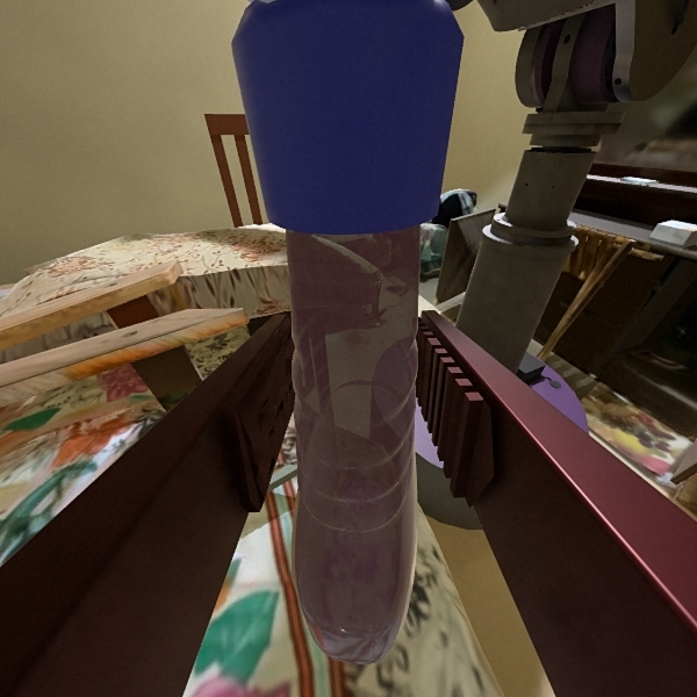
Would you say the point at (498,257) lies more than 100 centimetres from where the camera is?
nope

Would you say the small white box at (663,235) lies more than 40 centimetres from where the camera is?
yep

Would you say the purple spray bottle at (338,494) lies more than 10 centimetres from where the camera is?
nope

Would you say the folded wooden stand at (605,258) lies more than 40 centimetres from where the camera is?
yep

